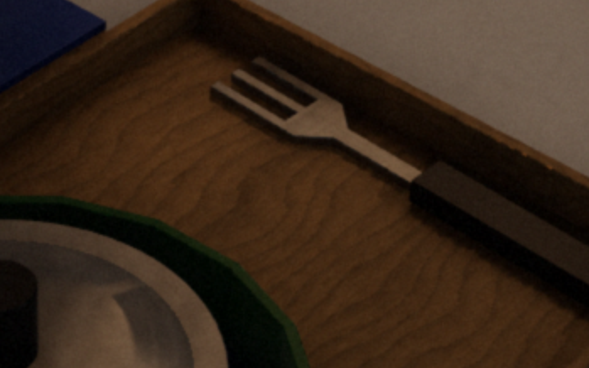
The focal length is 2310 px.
A straight line from the fork at (x=490, y=208) to the surface at (x=454, y=36) would be 8.9 centimetres long.
A straight line from the surface at (x=459, y=53) to the surface at (x=176, y=221) would be 11.3 centimetres long.
A straight line from the surface at (x=181, y=37) to the surface at (x=274, y=336) would be 15.5 centimetres long.
A straight line from the surface at (x=115, y=78) to the surface at (x=105, y=213) would be 10.3 centimetres long.
The fork at (x=490, y=208) is at a depth of 57.9 centimetres.
From where the picture was taken, the surface at (x=176, y=221) is about 57.8 centimetres away.
In this image, the depth of the surface at (x=115, y=78) is roughly 62.3 centimetres.
